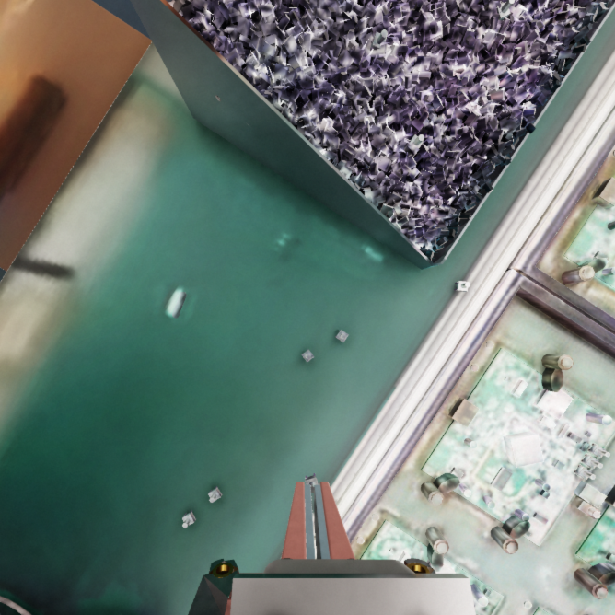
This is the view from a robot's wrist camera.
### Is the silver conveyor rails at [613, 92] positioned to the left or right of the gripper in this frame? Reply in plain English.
To reach the silver conveyor rails, the hand has to go right.

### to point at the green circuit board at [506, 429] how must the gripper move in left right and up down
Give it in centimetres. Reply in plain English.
To aim the arm at the green circuit board at [506, 429], jog it 13.5 cm right and 2.2 cm up.

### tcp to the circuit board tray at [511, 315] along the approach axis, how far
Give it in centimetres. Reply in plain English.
The remaining forward travel before the fingers are even with the circuit board tray at [511, 315] is 5.8 cm.

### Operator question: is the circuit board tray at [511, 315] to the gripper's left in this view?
no

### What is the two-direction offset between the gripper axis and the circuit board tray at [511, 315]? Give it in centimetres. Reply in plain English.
The alignment correction needed for the circuit board tray at [511, 315] in the gripper's own frame is 13.8 cm right and 9.9 cm up.

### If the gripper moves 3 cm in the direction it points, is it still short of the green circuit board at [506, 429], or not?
yes

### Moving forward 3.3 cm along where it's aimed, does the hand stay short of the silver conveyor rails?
yes

